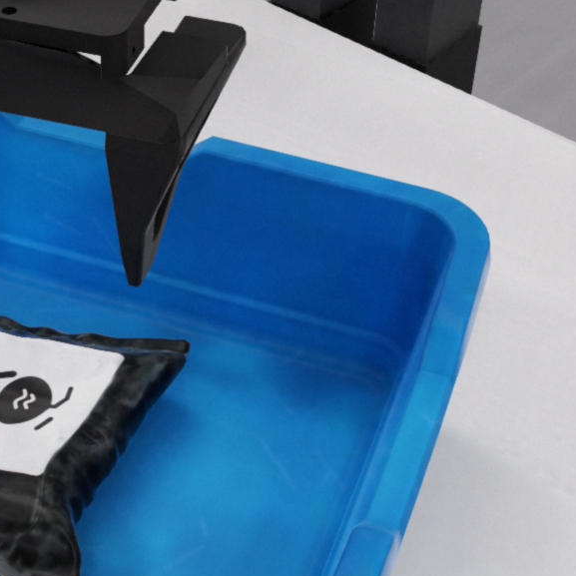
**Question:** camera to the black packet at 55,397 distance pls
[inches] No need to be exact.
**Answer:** 19 inches

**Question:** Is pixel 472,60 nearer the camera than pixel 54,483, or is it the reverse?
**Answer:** pixel 54,483

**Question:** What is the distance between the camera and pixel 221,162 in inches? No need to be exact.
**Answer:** 21 inches

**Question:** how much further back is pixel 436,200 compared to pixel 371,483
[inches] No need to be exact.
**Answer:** 3 inches

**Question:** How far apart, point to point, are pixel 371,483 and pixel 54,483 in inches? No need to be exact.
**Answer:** 4 inches

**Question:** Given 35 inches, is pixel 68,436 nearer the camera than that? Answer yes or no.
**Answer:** yes

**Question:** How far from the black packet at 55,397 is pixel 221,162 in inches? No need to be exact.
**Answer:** 4 inches

